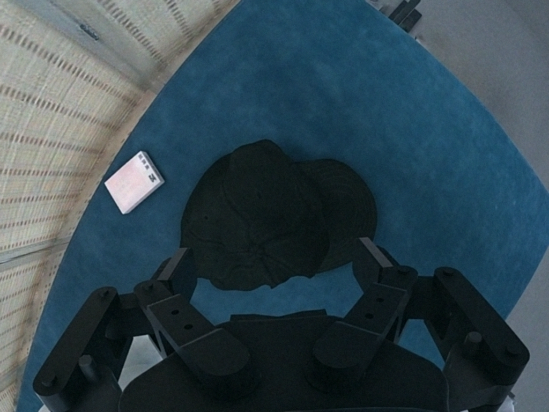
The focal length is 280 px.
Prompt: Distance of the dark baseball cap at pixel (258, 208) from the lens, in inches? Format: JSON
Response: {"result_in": 9.5}

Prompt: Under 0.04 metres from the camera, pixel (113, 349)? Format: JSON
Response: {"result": false}

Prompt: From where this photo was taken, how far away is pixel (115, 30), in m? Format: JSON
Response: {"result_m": 0.292}

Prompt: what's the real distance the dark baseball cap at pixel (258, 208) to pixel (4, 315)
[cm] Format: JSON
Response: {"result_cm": 77.0}

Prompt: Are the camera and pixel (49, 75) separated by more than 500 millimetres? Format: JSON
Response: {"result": false}

